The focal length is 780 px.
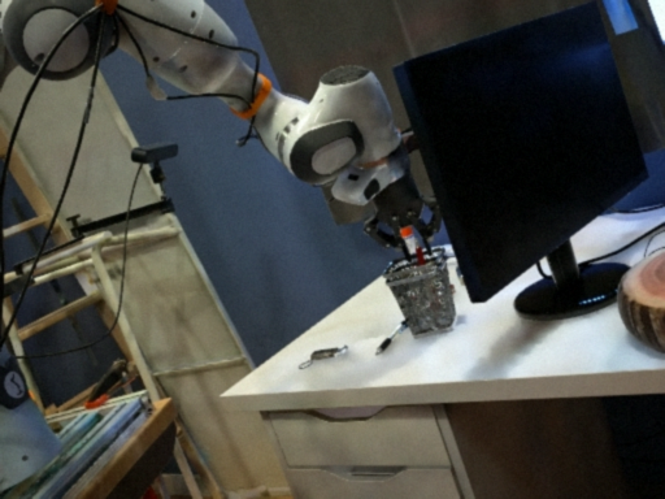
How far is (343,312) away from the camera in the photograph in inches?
63.60

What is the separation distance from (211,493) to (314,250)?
1.018 m

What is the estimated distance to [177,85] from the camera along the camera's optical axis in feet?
3.267

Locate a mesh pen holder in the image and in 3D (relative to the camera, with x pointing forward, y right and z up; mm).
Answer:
(429,332), at (1282, 159, -136)

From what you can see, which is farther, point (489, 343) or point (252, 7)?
point (252, 7)

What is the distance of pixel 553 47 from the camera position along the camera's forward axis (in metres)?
1.208

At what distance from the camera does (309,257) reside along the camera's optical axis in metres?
2.138

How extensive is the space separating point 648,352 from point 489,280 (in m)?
0.212

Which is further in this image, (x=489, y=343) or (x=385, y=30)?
(x=385, y=30)

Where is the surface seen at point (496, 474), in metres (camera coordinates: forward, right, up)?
(1.226, 0.258, -0.354)

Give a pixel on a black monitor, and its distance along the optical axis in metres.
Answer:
(534, 168), 1.127 metres

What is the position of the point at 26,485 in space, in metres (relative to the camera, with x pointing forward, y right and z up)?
(1.047, -0.411, -0.316)

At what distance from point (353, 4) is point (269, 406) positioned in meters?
0.944

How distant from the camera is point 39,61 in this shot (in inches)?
33.33

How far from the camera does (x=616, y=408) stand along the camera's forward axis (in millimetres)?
1801

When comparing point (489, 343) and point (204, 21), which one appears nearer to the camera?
point (204, 21)

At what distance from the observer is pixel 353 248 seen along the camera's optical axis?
6.716ft

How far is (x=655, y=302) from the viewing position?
930mm

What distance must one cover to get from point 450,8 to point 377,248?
25.92 inches
